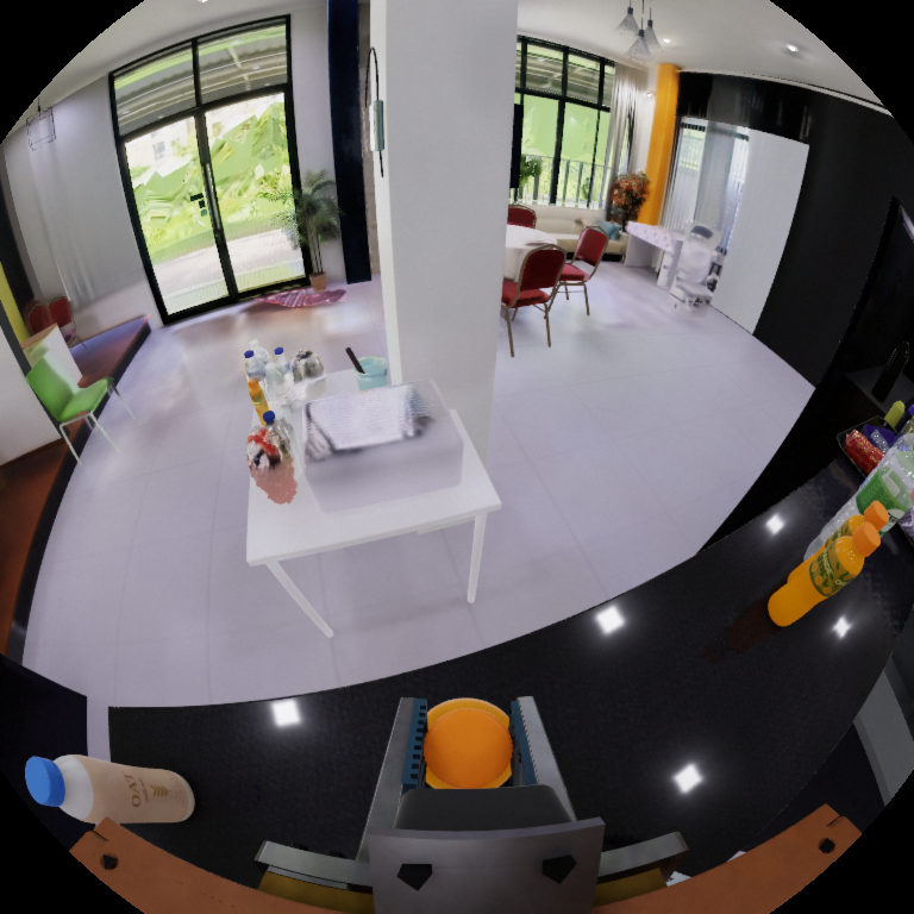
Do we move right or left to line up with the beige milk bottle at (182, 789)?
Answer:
left
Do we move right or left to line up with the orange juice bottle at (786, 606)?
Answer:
right
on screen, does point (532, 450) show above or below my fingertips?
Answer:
above
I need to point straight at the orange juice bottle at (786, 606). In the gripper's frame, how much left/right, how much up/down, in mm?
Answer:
right by 353 and down by 73
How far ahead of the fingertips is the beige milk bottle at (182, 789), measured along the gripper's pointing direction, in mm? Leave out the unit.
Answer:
53
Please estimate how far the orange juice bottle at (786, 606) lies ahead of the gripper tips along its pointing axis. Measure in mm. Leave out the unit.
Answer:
167
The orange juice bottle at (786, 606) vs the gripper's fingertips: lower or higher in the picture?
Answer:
higher
